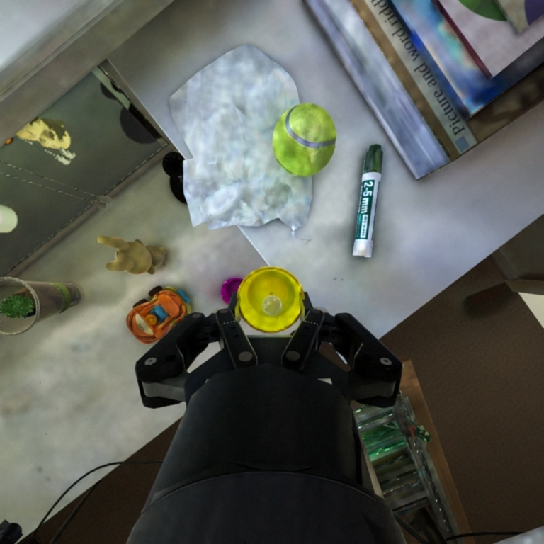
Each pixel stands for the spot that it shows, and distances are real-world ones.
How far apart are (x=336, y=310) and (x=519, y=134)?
0.294m

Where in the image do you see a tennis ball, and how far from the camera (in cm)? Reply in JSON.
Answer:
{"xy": [314, 134], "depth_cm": 19.6}

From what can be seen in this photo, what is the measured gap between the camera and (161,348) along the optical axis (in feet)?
0.411

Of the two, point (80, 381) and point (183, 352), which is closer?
point (183, 352)

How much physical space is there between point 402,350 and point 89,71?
167.6cm

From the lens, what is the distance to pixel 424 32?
0.197 meters

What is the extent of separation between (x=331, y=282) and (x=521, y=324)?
1.872 meters

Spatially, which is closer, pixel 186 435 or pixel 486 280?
pixel 186 435

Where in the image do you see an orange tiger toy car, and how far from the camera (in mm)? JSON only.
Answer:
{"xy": [158, 324], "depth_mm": 446}

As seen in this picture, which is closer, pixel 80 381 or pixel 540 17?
pixel 540 17

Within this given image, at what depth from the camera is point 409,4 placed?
0.195 m

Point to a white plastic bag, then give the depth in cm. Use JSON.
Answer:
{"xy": [223, 191], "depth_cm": 25.0}

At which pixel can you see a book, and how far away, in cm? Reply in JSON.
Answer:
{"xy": [494, 35], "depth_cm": 19.2}

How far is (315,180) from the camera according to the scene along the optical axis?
260 mm

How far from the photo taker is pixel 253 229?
262 mm

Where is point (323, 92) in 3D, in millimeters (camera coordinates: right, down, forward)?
(59, -205, 254)

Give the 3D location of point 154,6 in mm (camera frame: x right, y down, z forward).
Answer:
(-127, -286, 240)

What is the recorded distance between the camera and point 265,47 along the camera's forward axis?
25.1 cm

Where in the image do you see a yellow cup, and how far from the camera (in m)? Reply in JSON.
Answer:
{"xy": [260, 278], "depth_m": 0.223}

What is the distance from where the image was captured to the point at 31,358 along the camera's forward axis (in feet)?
1.584

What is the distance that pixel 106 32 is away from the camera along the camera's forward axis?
0.232m

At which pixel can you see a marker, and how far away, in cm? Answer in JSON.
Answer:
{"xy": [367, 194], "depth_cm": 24.4}

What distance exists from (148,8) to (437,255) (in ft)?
1.384
